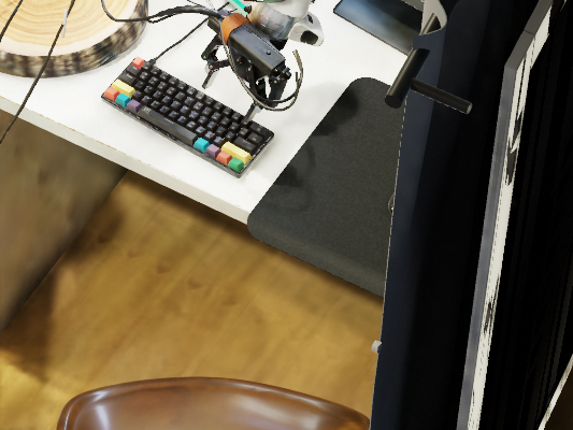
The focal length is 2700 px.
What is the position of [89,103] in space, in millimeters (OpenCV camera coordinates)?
(-336, -190, 4611)

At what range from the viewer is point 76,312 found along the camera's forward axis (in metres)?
5.25

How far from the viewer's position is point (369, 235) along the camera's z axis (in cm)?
443.8

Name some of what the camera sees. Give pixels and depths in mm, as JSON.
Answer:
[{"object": "black keyboard", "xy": [161, 95], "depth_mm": 4585}]

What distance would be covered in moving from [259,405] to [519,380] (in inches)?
43.54

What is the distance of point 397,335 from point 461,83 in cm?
34.8

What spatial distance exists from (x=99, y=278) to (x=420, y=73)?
2.74 m

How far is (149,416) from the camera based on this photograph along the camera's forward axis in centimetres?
452.2

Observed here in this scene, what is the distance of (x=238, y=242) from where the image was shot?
17.641ft

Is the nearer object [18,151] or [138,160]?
[138,160]

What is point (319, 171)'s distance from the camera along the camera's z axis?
4.52 metres

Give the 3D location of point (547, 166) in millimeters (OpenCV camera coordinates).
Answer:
(303, -57, 3131)

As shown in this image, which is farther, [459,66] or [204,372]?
[204,372]

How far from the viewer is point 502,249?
3.02 meters

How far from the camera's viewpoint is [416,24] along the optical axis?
4.73m

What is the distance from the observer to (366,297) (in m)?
5.30

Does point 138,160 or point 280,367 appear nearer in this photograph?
point 138,160

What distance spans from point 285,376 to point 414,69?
2.62 meters
